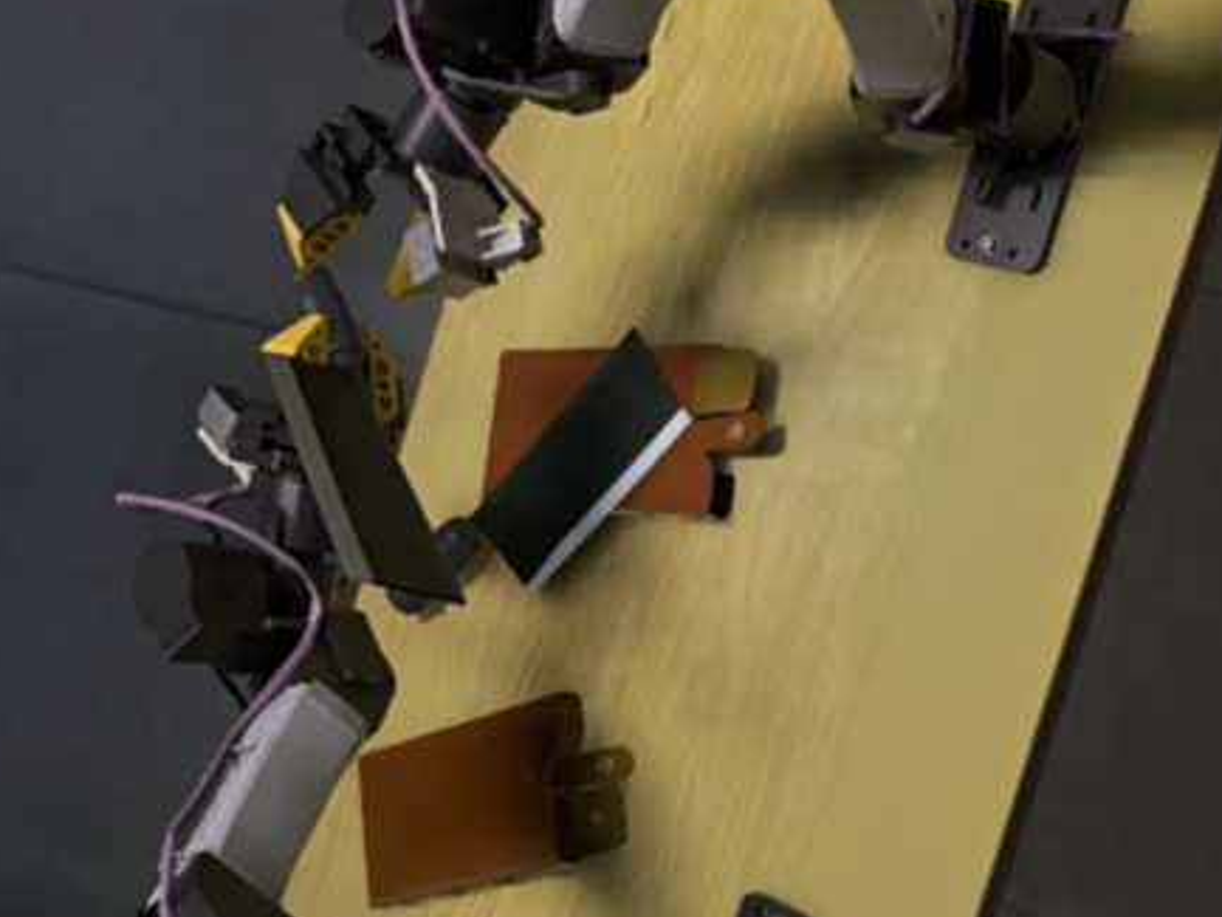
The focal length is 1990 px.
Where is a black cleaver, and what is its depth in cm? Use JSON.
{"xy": [371, 543], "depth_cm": 111.5}
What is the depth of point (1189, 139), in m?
1.159
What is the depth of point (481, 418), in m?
1.530
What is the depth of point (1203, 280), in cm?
193.9
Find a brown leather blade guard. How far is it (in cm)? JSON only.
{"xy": [413, 811], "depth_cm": 149.0}
